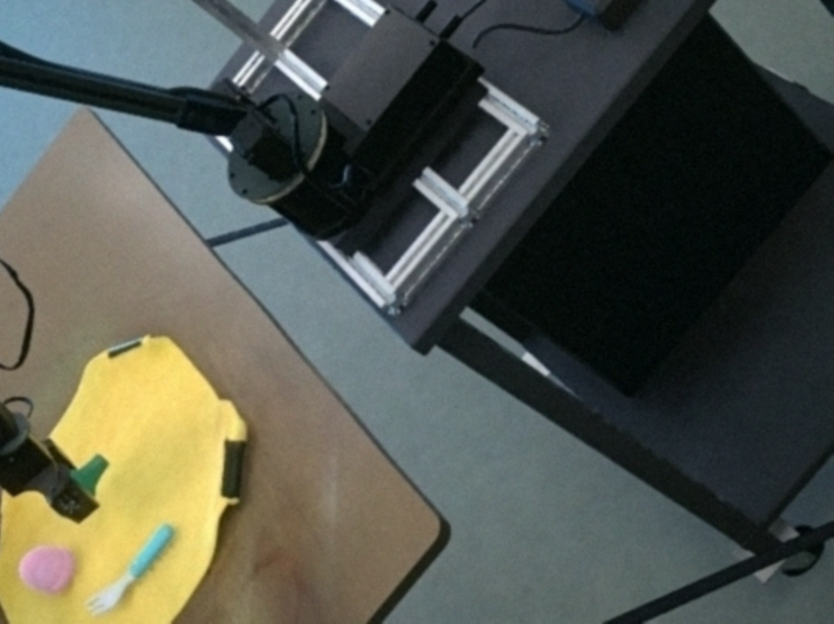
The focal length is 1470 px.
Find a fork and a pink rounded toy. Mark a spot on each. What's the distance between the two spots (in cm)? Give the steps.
Fork: pixel (147, 559), depth ≈ 124.4 cm
Pink rounded toy: pixel (50, 560), depth ≈ 130.2 cm
Difference across the image ≈ 9.4 cm
Depth difference = 130.2 − 124.4 = 5.8 cm
Straight-line distance = √(difference across the image² + depth difference²) = √(9.4² + 5.8²) = 11.0 cm
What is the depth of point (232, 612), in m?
1.168
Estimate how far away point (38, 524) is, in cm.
138.1
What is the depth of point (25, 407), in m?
1.480
